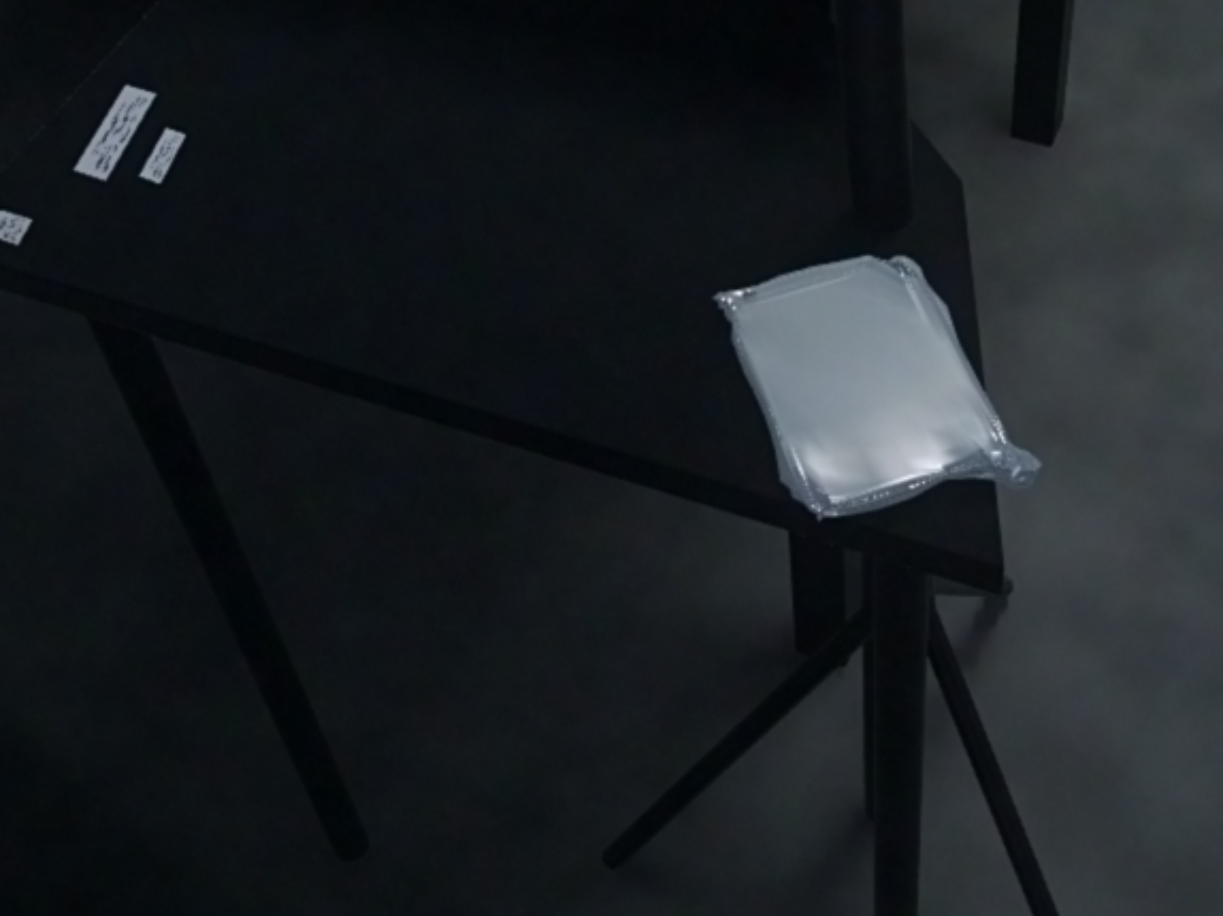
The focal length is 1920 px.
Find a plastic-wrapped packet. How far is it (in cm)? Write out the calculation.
Location: (876, 431)
Opposite edges: (769, 427), (964, 356)
Apparent size = √((964 - 769)² + (427 - 356)²) = 208 px
True size ≈ 8.3 cm
Depth = focal length · true size / apparent size = 1920 · 8.3 / 208 = 76.6 cm
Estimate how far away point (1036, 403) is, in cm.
155.1
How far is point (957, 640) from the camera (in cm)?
140.5
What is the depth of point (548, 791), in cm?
133.1
